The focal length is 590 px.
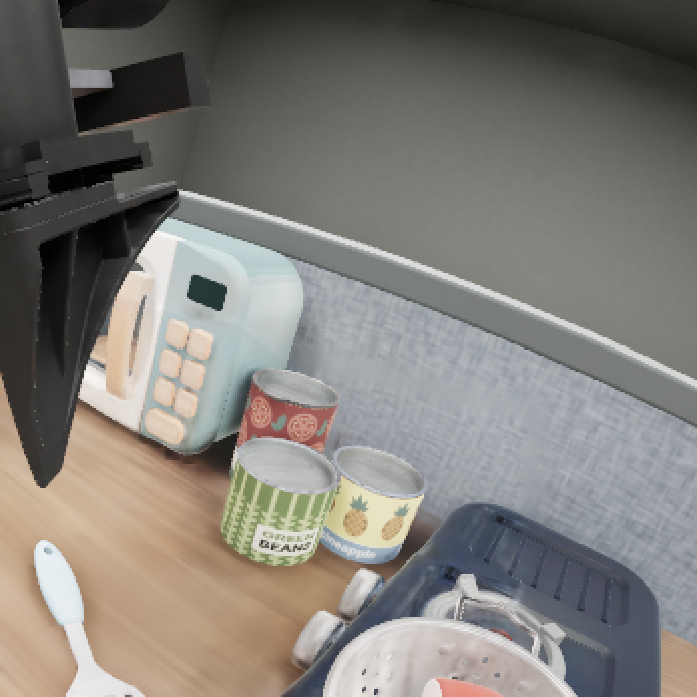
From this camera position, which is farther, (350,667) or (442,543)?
(442,543)

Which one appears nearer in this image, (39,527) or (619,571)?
(39,527)

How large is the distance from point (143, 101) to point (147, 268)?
0.19 m

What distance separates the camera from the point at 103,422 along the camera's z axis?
427 mm

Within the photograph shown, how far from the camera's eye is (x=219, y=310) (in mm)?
376

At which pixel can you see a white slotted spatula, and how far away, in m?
(99, 689), 0.198 m

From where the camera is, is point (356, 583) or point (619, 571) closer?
point (356, 583)

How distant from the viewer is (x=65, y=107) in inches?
6.64

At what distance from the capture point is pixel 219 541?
0.33m

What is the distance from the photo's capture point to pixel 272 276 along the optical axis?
414mm

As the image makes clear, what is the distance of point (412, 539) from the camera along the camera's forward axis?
404 mm

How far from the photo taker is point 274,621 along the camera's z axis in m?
0.28

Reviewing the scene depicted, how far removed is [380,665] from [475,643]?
1.43 inches

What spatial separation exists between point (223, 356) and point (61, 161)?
0.769ft

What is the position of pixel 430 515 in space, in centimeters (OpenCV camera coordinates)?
(6.6, 12.9, 44.6)

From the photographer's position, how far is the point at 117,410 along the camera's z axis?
1.404 feet

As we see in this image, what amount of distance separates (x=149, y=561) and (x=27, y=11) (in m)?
0.27

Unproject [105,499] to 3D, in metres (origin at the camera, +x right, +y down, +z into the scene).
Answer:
(-0.150, 0.092, 0.336)
